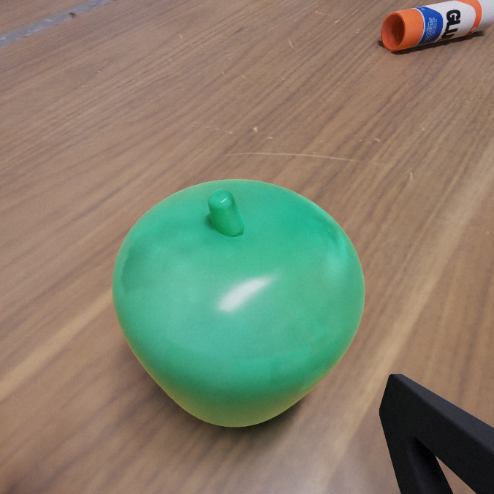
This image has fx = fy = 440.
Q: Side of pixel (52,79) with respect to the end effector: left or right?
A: Left
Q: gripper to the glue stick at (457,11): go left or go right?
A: Right
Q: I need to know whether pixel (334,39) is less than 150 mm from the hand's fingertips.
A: Nope
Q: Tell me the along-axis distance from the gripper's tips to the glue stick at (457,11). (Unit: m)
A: 0.302 m
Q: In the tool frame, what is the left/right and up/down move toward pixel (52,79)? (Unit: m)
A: Left by 0.097 m; up by 0.046 m
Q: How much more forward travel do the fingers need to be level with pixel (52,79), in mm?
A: 260 mm
